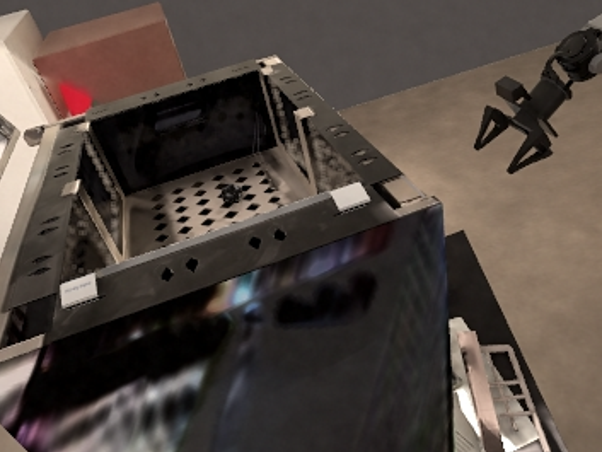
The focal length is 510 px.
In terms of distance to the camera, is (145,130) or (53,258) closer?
(53,258)

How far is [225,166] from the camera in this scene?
77.2 cm

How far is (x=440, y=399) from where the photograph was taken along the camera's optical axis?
0.492m

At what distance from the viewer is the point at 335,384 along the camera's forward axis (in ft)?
1.430

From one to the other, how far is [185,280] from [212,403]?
0.379ft

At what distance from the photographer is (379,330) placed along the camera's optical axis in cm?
41.8

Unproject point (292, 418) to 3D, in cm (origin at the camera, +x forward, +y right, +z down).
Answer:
(44.2, -0.7, 17.2)

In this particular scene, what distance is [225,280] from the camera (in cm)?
34.9

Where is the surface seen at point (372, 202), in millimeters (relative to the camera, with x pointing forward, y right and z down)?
(389, 55, -17)

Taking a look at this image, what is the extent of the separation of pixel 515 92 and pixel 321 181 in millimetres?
448

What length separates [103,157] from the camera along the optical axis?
0.708 metres

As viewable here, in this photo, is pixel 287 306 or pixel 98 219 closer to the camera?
pixel 287 306

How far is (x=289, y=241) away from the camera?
37.0 centimetres

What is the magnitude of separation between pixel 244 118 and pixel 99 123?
0.196 meters

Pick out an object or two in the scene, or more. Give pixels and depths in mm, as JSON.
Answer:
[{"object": "large perforated metal tray", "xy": [294, 190], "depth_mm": 668}, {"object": "large metal box", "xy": [277, 338], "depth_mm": 391}]

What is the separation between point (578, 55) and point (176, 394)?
841mm

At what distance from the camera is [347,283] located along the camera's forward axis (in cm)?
38.4
